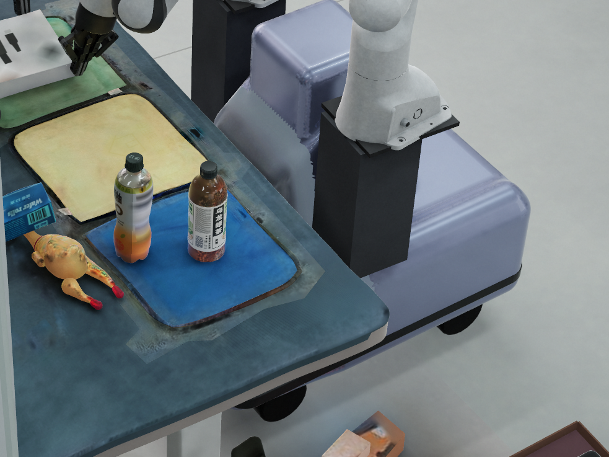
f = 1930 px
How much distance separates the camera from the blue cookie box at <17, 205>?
3.30 meters

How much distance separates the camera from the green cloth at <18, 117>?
3.59 meters

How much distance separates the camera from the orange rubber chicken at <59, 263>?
3.25 meters

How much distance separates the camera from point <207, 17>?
3.97 meters

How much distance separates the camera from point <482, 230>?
4.00 meters

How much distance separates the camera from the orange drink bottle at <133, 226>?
3.26 meters

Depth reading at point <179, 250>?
3.35 meters

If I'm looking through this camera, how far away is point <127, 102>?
3.64 meters

